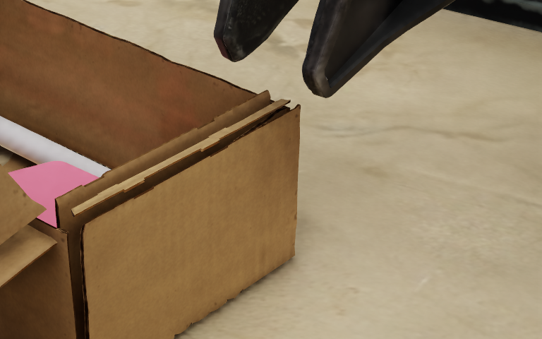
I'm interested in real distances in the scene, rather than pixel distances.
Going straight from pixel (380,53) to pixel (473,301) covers 17.4 cm.
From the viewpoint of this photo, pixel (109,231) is 40.6 cm away.
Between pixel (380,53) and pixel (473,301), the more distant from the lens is pixel (380,53).
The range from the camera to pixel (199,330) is 45.0 cm.
